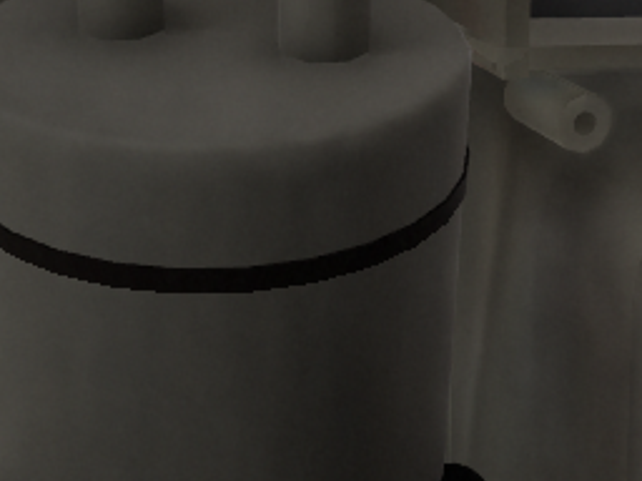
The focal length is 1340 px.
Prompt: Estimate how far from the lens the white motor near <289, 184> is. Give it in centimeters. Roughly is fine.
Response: 6 cm

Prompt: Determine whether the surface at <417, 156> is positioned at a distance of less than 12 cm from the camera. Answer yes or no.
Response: yes

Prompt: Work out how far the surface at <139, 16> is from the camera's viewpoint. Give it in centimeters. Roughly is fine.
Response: 7 cm

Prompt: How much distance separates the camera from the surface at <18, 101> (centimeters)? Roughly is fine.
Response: 6 cm

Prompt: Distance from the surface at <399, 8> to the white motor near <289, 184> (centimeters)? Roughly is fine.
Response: 2 cm

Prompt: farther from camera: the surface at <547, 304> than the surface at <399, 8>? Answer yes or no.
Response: yes

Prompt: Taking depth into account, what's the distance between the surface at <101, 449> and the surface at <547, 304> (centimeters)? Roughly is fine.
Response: 7 cm

